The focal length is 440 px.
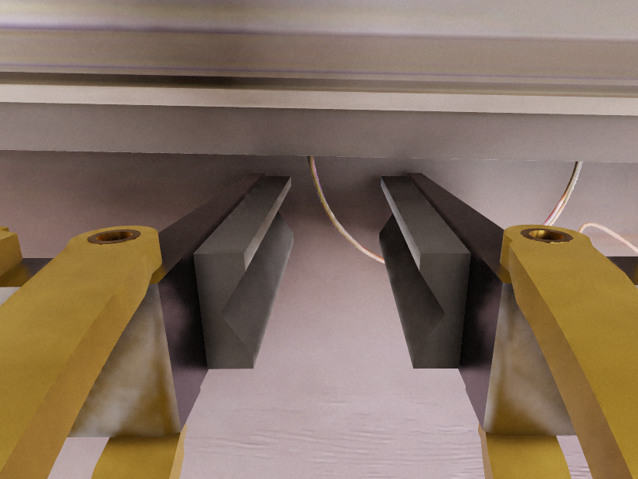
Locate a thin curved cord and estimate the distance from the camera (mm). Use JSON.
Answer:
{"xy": [320, 198], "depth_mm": 137}

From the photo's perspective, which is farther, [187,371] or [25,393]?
[187,371]

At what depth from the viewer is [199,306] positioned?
6.9cm

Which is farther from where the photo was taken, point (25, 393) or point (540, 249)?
point (540, 249)

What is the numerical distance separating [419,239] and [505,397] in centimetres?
2.7

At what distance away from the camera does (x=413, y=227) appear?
78mm

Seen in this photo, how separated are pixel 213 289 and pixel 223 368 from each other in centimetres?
1.4

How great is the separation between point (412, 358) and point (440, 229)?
23 millimetres

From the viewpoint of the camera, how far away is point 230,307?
7.4 centimetres

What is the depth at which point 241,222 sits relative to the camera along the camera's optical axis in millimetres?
82

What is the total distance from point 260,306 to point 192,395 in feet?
0.076

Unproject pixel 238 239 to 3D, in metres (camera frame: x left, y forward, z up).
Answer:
(0.013, 0.073, 0.000)

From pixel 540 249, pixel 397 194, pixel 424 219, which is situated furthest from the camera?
pixel 397 194

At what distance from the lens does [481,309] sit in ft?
0.194

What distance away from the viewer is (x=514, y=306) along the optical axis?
0.052 m

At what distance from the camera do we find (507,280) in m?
0.052

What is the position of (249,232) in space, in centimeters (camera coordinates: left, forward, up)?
(1.2, 7.7, 0.1)

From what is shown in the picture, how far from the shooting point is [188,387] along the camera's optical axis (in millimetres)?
64
